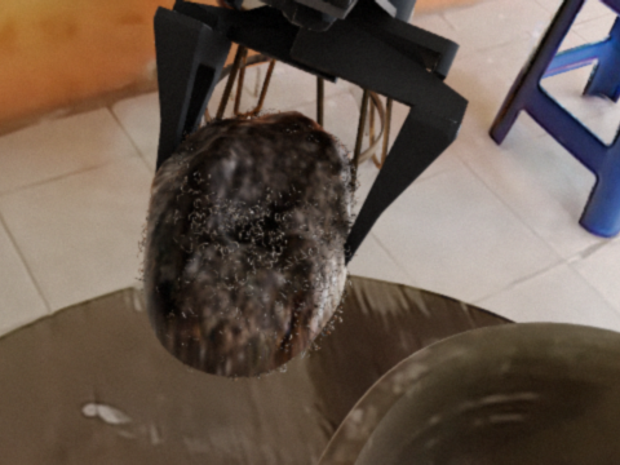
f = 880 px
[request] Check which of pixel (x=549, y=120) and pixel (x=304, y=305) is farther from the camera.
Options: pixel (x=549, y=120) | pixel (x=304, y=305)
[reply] pixel (x=549, y=120)
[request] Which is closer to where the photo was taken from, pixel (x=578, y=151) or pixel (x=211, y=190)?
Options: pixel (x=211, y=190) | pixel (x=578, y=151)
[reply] pixel (x=211, y=190)
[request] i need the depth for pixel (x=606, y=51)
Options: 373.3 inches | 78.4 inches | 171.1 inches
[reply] 78.4 inches
